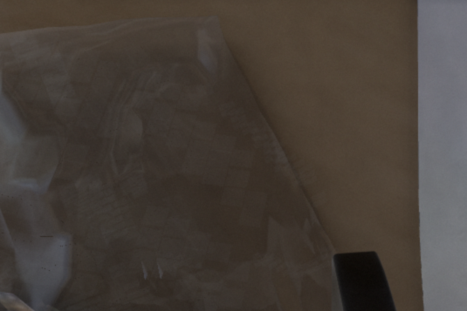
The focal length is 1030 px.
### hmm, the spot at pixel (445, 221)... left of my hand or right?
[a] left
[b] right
[b]

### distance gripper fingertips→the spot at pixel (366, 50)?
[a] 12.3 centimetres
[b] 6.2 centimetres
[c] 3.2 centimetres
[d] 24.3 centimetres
[a]

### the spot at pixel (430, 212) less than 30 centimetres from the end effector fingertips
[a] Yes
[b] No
[a]

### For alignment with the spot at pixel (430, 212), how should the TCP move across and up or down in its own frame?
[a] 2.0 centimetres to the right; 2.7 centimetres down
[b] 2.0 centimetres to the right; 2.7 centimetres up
[a]

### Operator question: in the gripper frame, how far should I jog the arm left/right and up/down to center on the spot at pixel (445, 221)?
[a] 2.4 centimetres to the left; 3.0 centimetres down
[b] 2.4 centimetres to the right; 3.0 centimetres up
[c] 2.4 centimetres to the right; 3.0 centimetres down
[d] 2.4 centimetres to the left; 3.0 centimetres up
[c]

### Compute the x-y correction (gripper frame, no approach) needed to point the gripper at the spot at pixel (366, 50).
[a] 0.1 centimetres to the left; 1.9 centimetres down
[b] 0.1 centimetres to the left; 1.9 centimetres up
[b]

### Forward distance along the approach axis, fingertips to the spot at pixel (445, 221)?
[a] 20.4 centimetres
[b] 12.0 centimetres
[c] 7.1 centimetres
[b]

